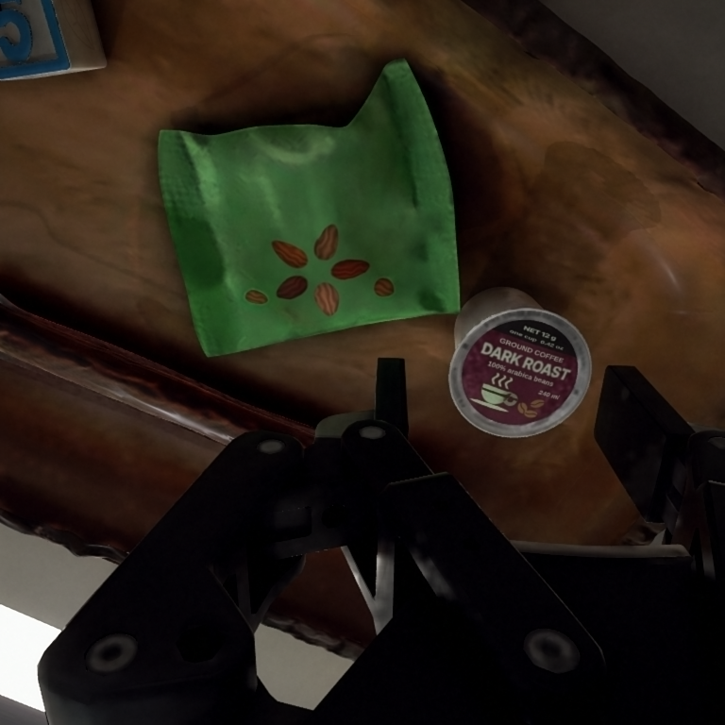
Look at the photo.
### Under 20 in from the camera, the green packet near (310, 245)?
yes

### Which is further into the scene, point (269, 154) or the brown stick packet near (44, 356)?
the brown stick packet near (44, 356)

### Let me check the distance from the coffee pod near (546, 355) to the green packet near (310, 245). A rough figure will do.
4 in

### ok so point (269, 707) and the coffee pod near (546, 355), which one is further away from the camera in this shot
the coffee pod near (546, 355)

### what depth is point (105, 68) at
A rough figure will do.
9 in

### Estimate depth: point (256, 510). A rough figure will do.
4 in

